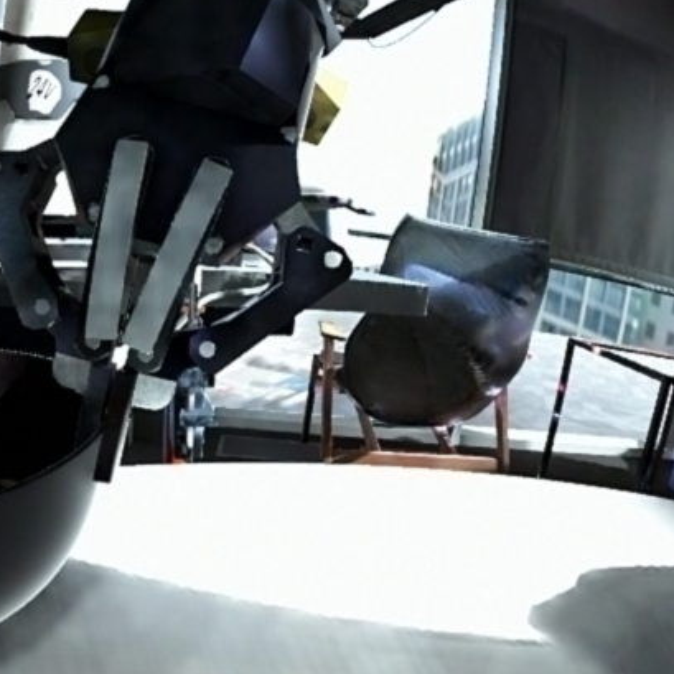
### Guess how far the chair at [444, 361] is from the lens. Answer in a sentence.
It's 1846 mm away.

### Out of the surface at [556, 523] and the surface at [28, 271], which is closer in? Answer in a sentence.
The surface at [28, 271] is closer.

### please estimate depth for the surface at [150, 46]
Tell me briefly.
Around 146 mm.

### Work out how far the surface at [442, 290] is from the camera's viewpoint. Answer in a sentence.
That's 1674 mm.

